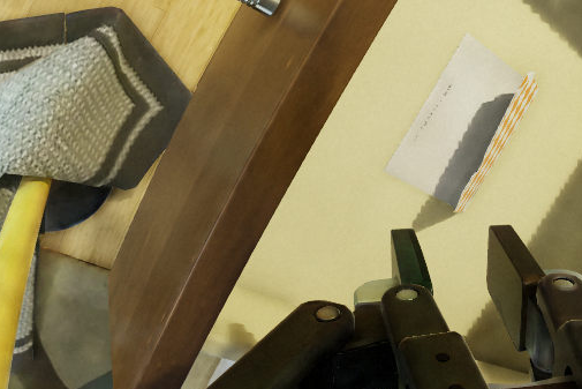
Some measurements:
Please report the distance between the lens and the white paper.
a. 0.335m
b. 0.540m
c. 0.208m
Answer: a
Measure the white paper for me, longest side.
a. 0.150m
b. 0.093m
Answer: b
